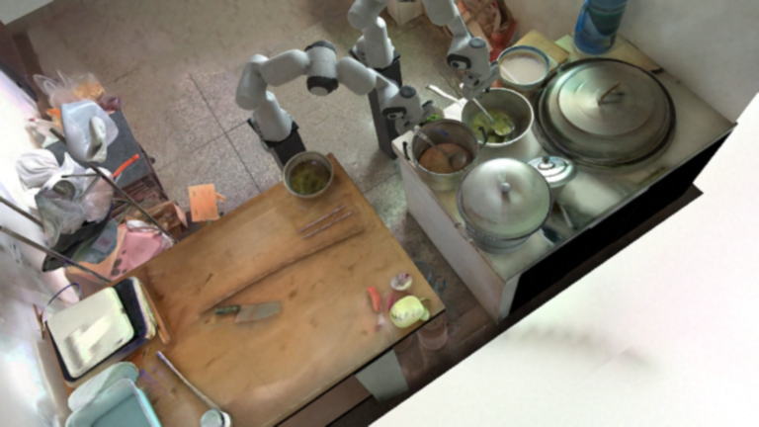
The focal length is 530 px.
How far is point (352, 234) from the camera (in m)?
2.206
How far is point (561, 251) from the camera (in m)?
2.321
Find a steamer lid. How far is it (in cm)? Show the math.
Location: (494, 190)
Edge pixels: (459, 198), (549, 198)
Size in pixels = 549 − 459 = 90 px
Real size ≈ 32.8 cm
Distance = focal length × real size ÷ size in pixels = 530 × 32.8 ÷ 90 = 193.2 cm
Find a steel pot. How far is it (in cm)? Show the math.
Location: (433, 171)
Edge pixels: (418, 174), (472, 130)
Size in pixels = √((472 − 418)² + (174 − 130)²) = 70 px
Real size ≈ 30.8 cm
Distance = focal length × real size ÷ size in pixels = 530 × 30.8 ÷ 70 = 233.2 cm
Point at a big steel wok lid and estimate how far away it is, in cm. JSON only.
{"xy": [617, 94], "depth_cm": 235.8}
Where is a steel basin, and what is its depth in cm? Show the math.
Location: (313, 171)
Edge pixels: (281, 174), (333, 174)
Size in pixels = 333 − 281 = 52 px
Real size ≈ 22.2 cm
Distance = focal length × real size ÷ size in pixels = 530 × 22.2 ÷ 52 = 226.3 cm
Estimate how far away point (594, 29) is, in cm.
248.0
